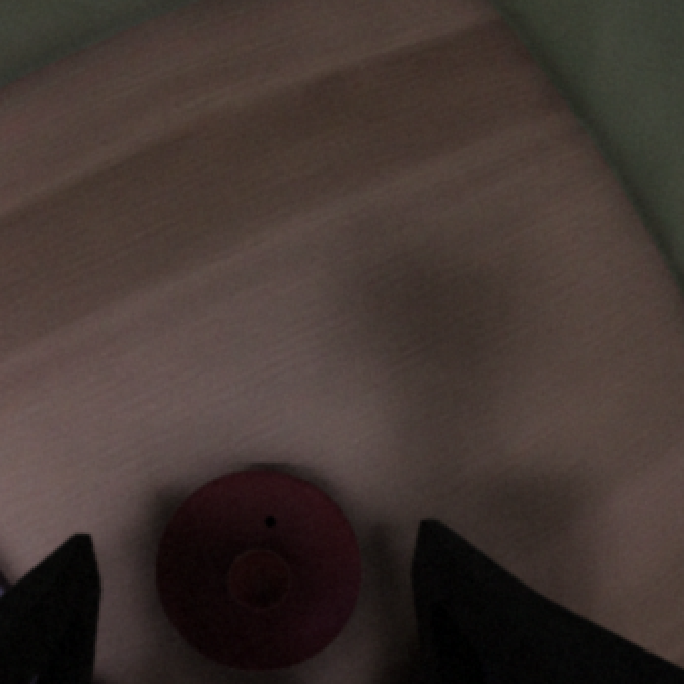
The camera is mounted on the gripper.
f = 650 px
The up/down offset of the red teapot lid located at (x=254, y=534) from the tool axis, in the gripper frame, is 10 millimetres down.
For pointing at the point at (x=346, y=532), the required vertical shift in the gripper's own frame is down.
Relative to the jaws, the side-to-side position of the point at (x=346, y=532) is 20 millimetres right.
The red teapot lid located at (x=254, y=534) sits 20 millimetres from the gripper's fingertips.
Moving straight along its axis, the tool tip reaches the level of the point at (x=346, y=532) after 20 millimetres.
